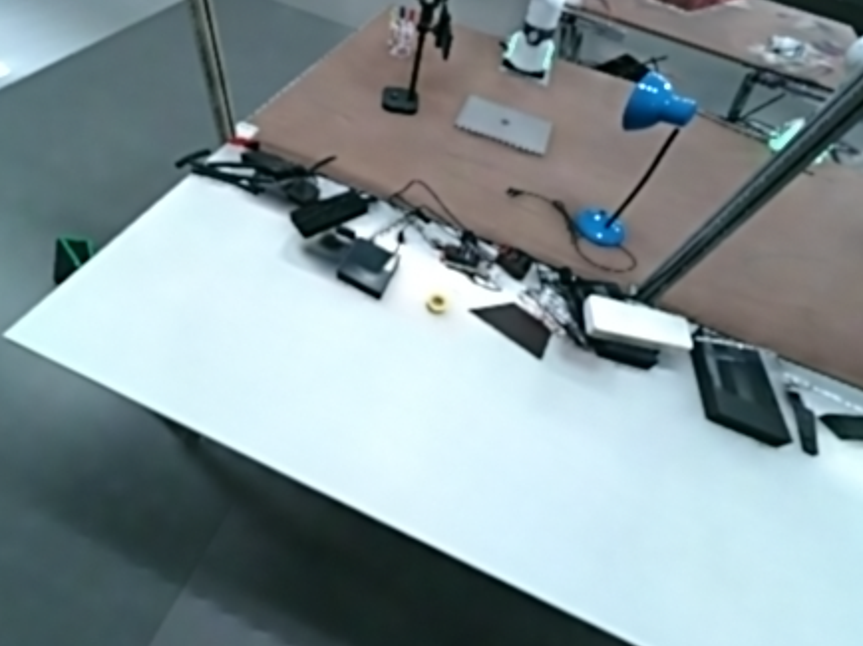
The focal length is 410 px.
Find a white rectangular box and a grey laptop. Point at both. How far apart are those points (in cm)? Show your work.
White rectangular box: pixel (643, 330), depth ≈ 89.4 cm
Grey laptop: pixel (523, 130), depth ≈ 137.5 cm
Gap across the image ≈ 66.7 cm
Depth gap = 137.5 − 89.4 = 48.1 cm
Distance = √(gap across the image² + depth gap²) = √(66.7² + 48.1²) = 82.2 cm
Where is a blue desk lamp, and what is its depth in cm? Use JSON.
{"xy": [603, 227], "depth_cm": 113.5}
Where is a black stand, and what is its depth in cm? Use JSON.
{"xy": [400, 102], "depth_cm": 135.6}
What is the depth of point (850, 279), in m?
1.213
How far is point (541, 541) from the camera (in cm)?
70.4
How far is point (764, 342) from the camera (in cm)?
102.7
